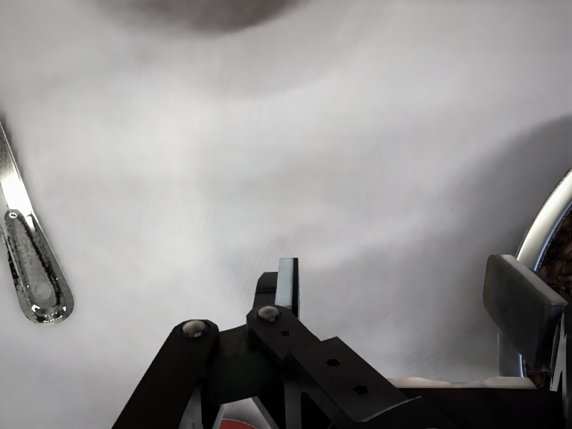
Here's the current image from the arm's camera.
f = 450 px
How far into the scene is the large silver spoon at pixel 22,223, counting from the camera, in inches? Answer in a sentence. In camera coordinates, the large silver spoon at pixel 22,223 has a depth of 9.4 in.
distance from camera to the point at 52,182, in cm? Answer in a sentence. In camera coordinates, the point at 52,182 has a depth of 24.1 cm.
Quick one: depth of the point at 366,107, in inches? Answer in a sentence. The point at 366,107 has a depth from the camera of 9.5 in.
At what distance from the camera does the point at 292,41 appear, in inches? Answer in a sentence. The estimated depth of the point at 292,41 from the camera is 9.3 in.
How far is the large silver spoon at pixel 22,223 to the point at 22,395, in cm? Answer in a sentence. A string stretched from the large silver spoon at pixel 22,223 to the point at 22,395 would measure 9.9 cm.
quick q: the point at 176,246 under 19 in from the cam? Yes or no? yes
